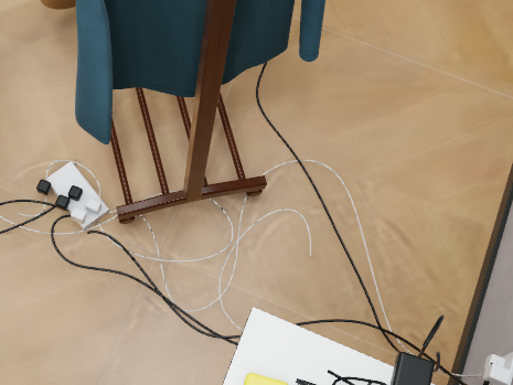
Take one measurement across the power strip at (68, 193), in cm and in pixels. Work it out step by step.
Real span ≈ 17.3 cm
Edge pixels: (53, 174), (93, 224)
Span in the image = √((93 - 53)² + (224 - 174)²) = 64 px
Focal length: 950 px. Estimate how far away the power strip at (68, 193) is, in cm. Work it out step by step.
Depth = focal length × real span / span in the image = 950 × 17.3 / 64 = 256.8 cm
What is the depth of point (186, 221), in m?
2.512
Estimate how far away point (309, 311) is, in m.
2.414
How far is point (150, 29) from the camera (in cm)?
181.6
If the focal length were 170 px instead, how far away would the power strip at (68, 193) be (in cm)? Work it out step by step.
Depth = focal length × real span / span in the image = 170 × 17.3 / 64 = 46.0 cm
